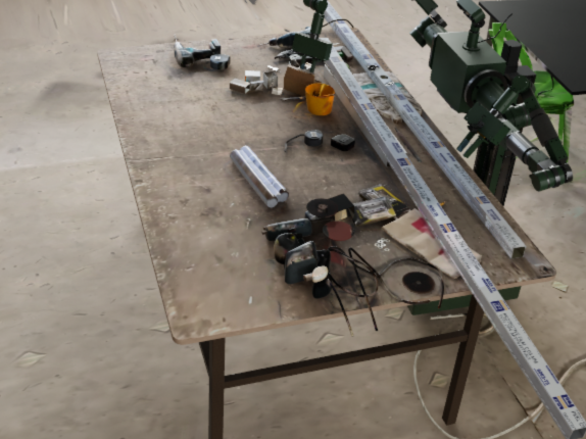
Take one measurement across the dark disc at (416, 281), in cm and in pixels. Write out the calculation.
Physical size ≈ 10.2 cm
Endpoints: (402, 278), (434, 286)
Size in the image = √((434 − 402)² + (286 − 278)²) = 33 px
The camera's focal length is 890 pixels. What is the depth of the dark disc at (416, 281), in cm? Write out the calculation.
Distance from the camera = focal length × physical size / size in the image = 890 × 10.2 / 33 = 275.1 cm
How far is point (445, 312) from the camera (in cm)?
388.8
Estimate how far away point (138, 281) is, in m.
3.907
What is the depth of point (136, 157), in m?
3.182
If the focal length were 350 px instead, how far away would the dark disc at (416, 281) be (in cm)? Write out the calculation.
Distance from the camera = focal length × physical size / size in the image = 350 × 10.2 / 33 = 108.2 cm
